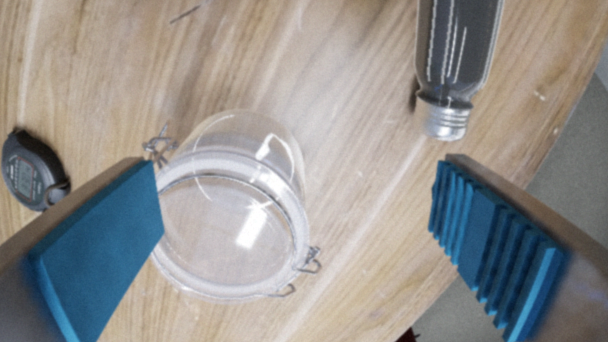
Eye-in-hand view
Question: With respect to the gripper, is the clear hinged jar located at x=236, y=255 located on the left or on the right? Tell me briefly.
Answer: Should be left.

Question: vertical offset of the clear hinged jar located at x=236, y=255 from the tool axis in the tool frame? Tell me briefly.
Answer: Move 4.4 cm down.

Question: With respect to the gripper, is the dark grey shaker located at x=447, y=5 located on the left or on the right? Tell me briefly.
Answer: Should be right.

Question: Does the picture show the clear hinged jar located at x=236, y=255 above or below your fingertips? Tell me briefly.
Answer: The clear hinged jar located at x=236, y=255 appears below the fingertips in the picture.

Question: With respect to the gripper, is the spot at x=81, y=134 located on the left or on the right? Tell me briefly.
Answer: Should be left.

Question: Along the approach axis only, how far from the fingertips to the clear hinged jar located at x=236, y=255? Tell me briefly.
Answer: Approximately 4.0 cm.

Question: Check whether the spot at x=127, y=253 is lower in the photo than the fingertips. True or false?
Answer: True.

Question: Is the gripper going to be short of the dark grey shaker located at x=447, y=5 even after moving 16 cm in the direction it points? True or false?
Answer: False

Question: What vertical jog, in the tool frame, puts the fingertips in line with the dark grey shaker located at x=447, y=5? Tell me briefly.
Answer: Shift 6.6 cm up to line up.

